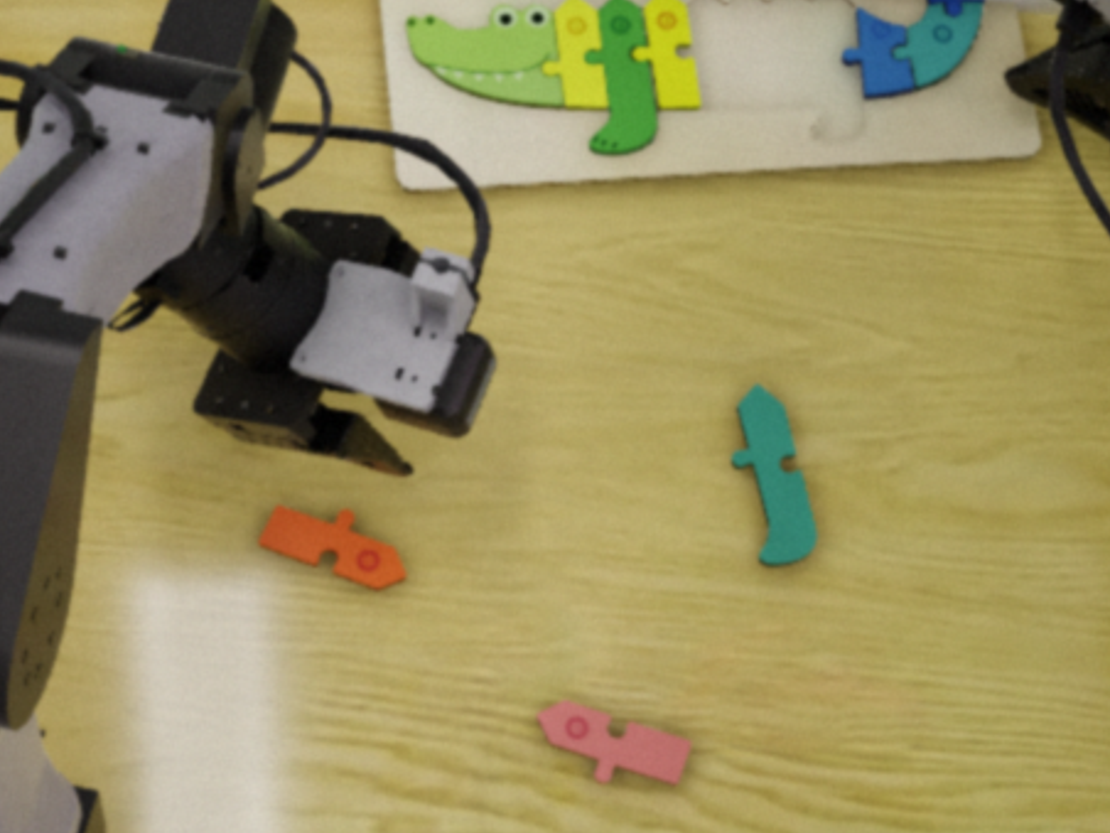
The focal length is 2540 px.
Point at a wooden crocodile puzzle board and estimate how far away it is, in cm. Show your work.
Location: (777, 55)
Edges: (385, 68), (1036, 115)
Span in pixels = √((1036 − 385)² + (115 − 68)²) = 653 px
True span ≈ 32.8 cm
Distance from the camera = focal length × true span ÷ span in pixels = 2540 × 32.8 ÷ 653 = 127.6 cm
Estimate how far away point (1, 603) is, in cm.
73.4
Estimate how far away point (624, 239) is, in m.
1.248
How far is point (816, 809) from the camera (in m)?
1.143
